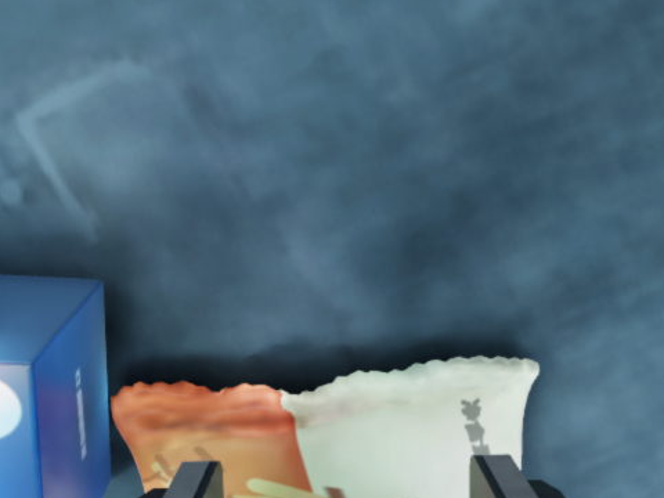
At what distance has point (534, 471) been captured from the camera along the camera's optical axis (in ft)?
0.675

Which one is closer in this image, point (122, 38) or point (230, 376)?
point (122, 38)

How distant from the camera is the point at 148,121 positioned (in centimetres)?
18.0

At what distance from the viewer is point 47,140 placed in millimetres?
181

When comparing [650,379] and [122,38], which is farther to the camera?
[650,379]

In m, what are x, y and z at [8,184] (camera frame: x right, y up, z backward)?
(-0.073, 0.015, -0.184)

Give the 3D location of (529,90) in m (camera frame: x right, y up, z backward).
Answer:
(0.044, 0.035, -0.180)

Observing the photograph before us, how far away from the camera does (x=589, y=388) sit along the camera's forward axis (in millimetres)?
200

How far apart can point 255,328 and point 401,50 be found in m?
0.073

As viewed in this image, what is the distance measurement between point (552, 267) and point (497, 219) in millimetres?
18

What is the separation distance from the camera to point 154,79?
0.178 m

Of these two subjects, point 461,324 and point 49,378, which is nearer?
point 49,378

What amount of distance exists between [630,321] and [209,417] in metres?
0.103

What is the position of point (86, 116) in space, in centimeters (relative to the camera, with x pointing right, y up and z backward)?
(-5.5, 2.9, -18.0)

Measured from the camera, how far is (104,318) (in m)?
0.192

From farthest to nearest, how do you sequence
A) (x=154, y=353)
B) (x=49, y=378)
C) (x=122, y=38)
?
(x=154, y=353) > (x=122, y=38) > (x=49, y=378)

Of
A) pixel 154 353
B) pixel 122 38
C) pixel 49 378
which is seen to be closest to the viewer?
pixel 49 378

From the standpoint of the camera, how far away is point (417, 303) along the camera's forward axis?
193mm

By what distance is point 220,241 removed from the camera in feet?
0.617

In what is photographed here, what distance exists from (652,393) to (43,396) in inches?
5.60

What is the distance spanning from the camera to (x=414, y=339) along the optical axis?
0.195m
